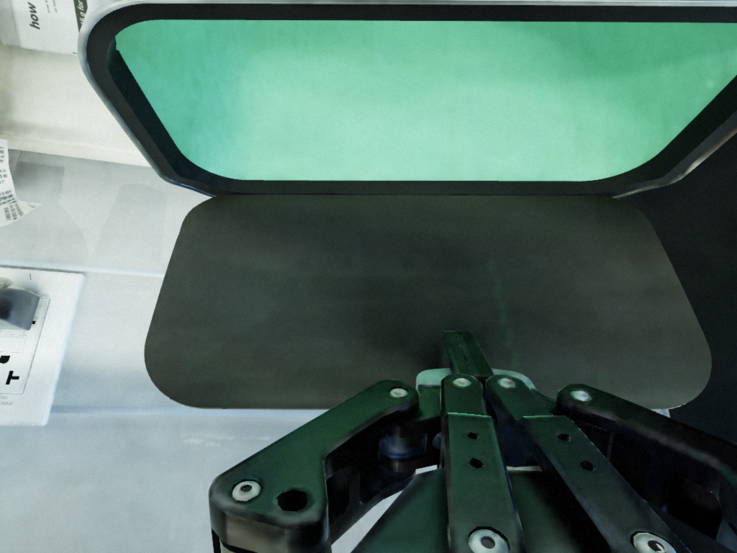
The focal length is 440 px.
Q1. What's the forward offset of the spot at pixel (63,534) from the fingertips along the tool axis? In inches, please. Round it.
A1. 3

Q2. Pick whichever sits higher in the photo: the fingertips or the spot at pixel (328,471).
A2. the fingertips

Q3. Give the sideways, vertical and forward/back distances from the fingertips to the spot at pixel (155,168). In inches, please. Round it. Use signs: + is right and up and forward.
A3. -5, +3, +2

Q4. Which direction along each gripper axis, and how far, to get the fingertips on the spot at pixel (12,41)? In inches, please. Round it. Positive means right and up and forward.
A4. -13, +6, +9

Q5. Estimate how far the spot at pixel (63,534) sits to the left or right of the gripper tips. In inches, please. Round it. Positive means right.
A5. -9

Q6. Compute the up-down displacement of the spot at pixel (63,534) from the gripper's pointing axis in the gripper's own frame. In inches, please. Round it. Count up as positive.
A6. -6

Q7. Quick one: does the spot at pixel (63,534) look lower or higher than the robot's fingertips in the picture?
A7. lower

